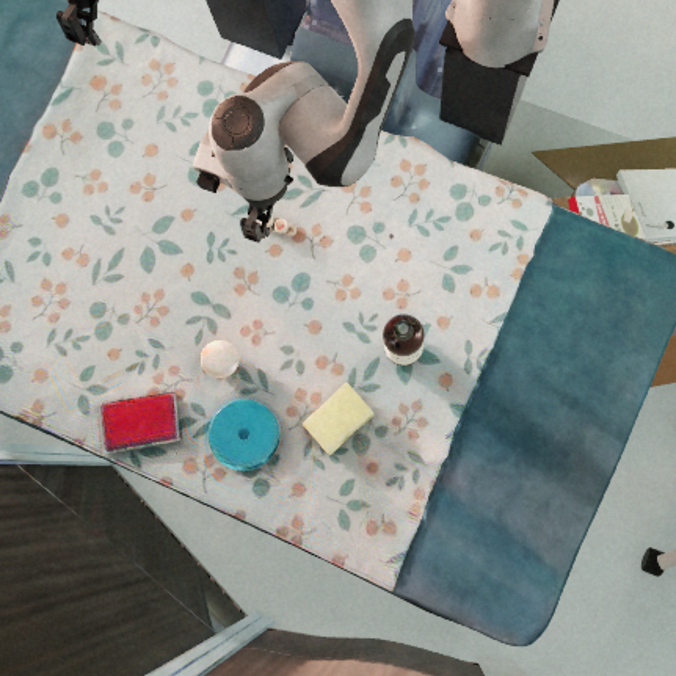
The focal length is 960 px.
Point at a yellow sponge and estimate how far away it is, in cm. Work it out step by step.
Location: (350, 417)
Endpoints: (315, 439), (360, 398)
Size in the image = sqrt((360 - 315)**2 + (439 - 398)**2) = 61 px
Actual size ~ 10.0 cm
Distance = focal length * actual size / size in the image = 960 * 10.0 / 61 = 157.4 cm
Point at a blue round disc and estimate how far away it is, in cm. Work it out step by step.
Location: (253, 438)
Endpoints: (208, 434), (280, 434)
Size in the image = 280 - 208 = 72 px
Actual size ~ 11.8 cm
Distance = focal length * actual size / size in the image = 960 * 11.8 / 72 = 157.3 cm
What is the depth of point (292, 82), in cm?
124.1
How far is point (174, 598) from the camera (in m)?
1.787
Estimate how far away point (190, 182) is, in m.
1.672
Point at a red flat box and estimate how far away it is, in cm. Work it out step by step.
Location: (124, 424)
Endpoints: (102, 428), (177, 416)
Size in the image = sqrt((177 - 102)**2 + (428 - 416)**2) = 76 px
Actual size ~ 12.5 cm
Distance = focal length * actual size / size in the image = 960 * 12.5 / 76 = 157.9 cm
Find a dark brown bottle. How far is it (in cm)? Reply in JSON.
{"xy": [396, 348], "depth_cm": 146.7}
